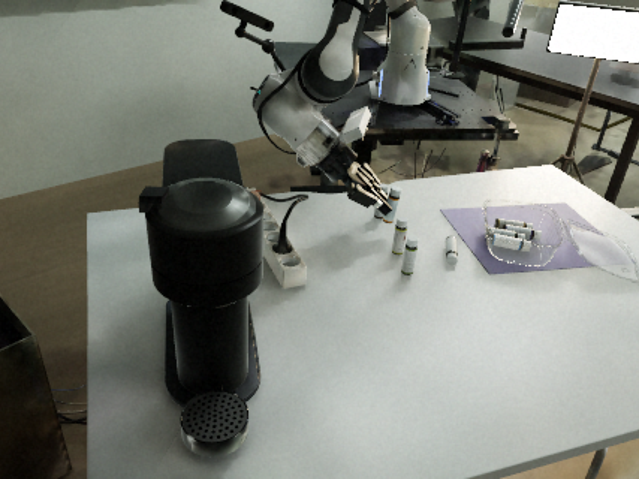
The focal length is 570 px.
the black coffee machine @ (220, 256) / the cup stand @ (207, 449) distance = 10.1 inches
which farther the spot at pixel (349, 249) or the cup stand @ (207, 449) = The spot at pixel (349, 249)
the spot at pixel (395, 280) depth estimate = 42.6 inches
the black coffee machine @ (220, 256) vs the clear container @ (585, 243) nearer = The black coffee machine
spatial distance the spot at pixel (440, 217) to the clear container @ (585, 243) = 11.9 inches
